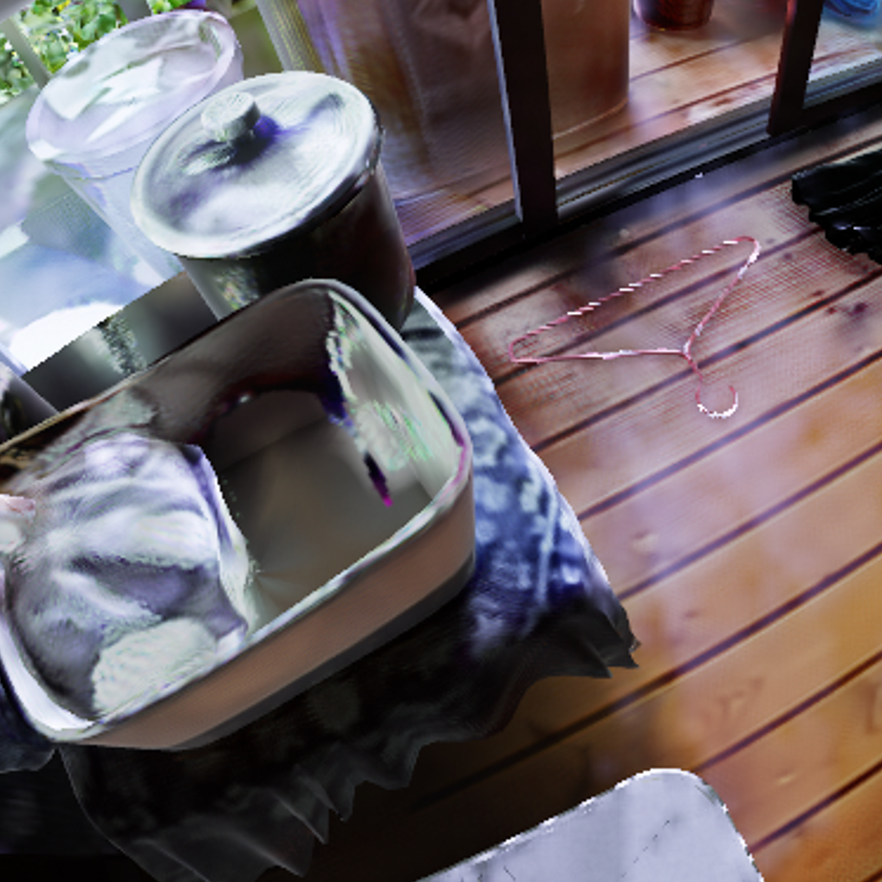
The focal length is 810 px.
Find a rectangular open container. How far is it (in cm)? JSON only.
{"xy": [315, 436], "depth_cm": 62.5}
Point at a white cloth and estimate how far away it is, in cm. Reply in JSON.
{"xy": [91, 615], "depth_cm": 45.4}
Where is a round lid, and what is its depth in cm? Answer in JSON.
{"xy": [280, 157], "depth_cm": 50.0}
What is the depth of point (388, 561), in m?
0.426
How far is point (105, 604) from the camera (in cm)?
45.6
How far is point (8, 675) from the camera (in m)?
0.428
